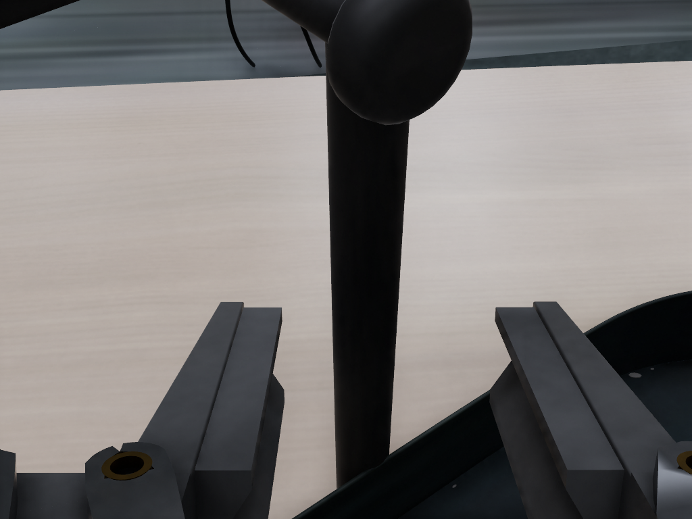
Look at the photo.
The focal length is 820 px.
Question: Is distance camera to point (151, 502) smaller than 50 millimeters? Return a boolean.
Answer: false

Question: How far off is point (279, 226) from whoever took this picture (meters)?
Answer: 0.29 meters, roughly.

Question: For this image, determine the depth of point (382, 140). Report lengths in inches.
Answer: It's about 5 inches away.

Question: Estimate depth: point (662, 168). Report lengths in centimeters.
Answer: Estimated at 31 centimeters.

